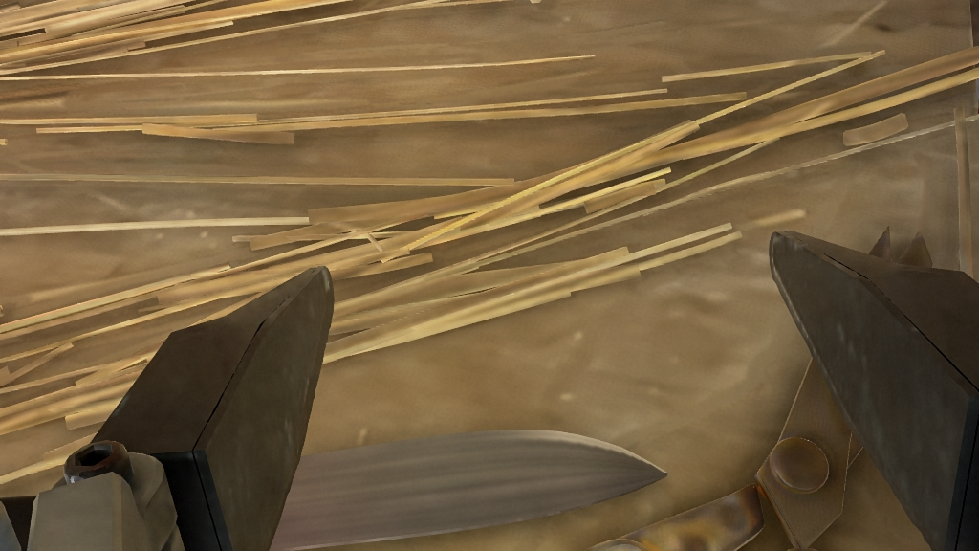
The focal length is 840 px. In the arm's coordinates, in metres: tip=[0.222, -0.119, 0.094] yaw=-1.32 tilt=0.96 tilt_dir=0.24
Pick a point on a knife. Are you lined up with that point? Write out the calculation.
Knife: at (493, 471)
Going straight down, the gripper lands at: (546, 449)
Error right in the picture ≈ -0.015 m
Error up in the picture ≈ -0.005 m
Picture right, in the arm's axes = (cos(yaw), sin(yaw)) = (cos(-1.32), sin(-1.32)) = (0.248, -0.969)
Picture up, in the arm's axes = (-sin(yaw), cos(yaw)) = (0.969, 0.248)
Move = error right × picture right + error up × picture up = -0.015 × (0.248, -0.969) + (-0.005) × (0.969, 0.248) = (-0.009, 0.013) m
Target = tip + move = (0.222, -0.119) + (-0.009, 0.013) = (0.213, -0.106) m
Length of the move = √((-0.009)² + 0.013²) = 0.016 m
Lined up (within 0.02 m)? 0.016 < 0.02, so yes
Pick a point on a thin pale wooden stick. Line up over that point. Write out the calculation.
Thin pale wooden stick: at (163, 223)
Going straight down, the gripper lands at: (546, 449)
Error right in the picture ≈ -0.118 m
Error up in the picture ≈ 0.085 m
Picture right, in the arm's axes = (cos(yaw), sin(yaw)) = (cos(-1.32), sin(-1.32)) = (0.248, -0.969)
Picture up, in the arm's axes = (-sin(yaw), cos(yaw)) = (0.969, 0.248)
Move = error right × picture right + error up × picture up = -0.118 × (0.248, -0.969) + 0.085 × (0.969, 0.248) = (0.053, 0.135) m
Target = tip + move = (0.222, -0.119) + (0.053, 0.135) = (0.275, 0.016) m
Length of the move = √(0.053² + 0.135²) = 0.145 m
Lined up before the move (within 0.02 m)? 0.145 ≥ 0.02, so no
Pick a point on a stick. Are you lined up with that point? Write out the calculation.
Stick: at (946, 125)
Going straight down, the gripper lands at: (546, 449)
Error right in the picture ≈ 0.133 m
Error up in the picture ≈ 0.094 m
Picture right, in the arm's axes = (cos(yaw), sin(yaw)) = (cos(-1.32), sin(-1.32)) = (0.248, -0.969)
Picture up, in the arm's axes = (-sin(yaw), cos(yaw)) = (0.969, 0.248)
Move = error right × picture right + error up × picture up = 0.133 × (0.248, -0.969) + 0.094 × (0.969, 0.248) = (0.124, -0.106) m
Target = tip + move = (0.222, -0.119) + (0.124, -0.106) = (0.346, -0.225) m
Length of the move = √(0.124² + (-0.106)²) = 0.163 m
Lined up (within 0.02 m)? 0.163 ≥ 0.02, so no
